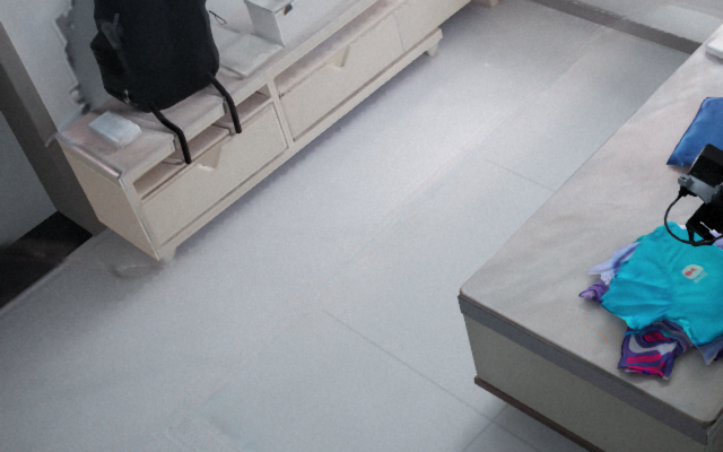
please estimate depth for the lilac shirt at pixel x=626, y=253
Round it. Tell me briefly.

It's about 2.7 m away.

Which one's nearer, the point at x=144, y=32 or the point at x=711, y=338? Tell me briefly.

It's the point at x=711, y=338.

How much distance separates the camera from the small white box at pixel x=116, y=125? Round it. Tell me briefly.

Estimated at 3.5 m.

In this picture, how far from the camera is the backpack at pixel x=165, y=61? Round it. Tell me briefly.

The backpack at pixel x=165, y=61 sits about 3.5 m away.

